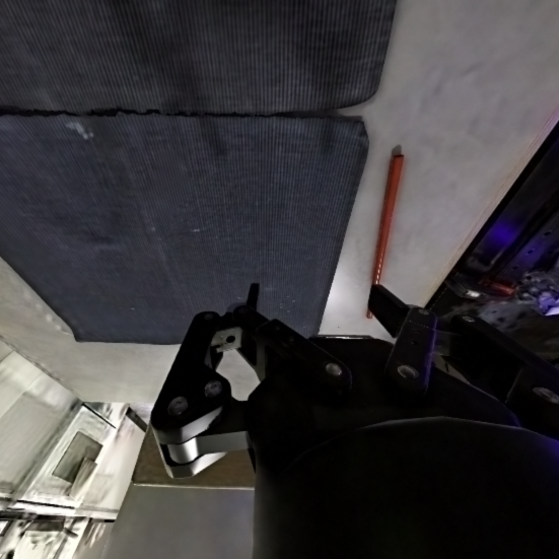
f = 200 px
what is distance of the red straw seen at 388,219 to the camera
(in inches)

8.3 in from the camera.

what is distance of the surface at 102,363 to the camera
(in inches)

16.0 in from the camera.

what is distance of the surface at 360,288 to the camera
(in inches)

11.3 in from the camera.

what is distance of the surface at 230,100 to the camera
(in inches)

5.6 in from the camera.

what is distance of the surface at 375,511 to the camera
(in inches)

1.2 in from the camera.

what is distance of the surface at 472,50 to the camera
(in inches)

5.4 in from the camera.

